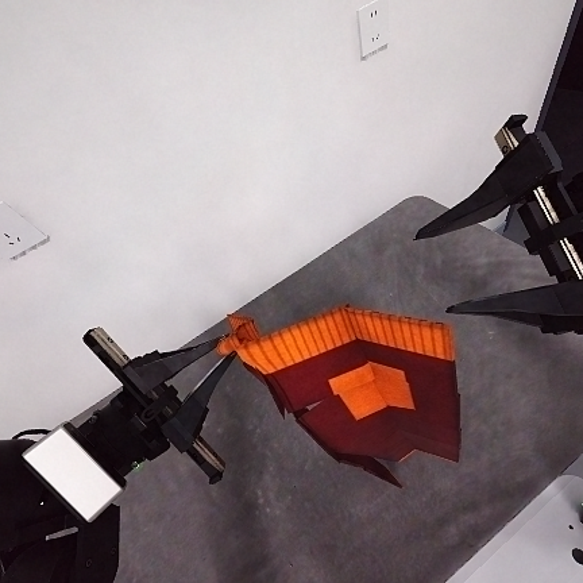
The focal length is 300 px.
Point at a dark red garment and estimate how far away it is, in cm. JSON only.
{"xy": [400, 382], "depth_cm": 25.8}
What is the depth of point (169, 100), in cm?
57.0
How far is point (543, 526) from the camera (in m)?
0.500
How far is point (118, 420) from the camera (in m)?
0.241
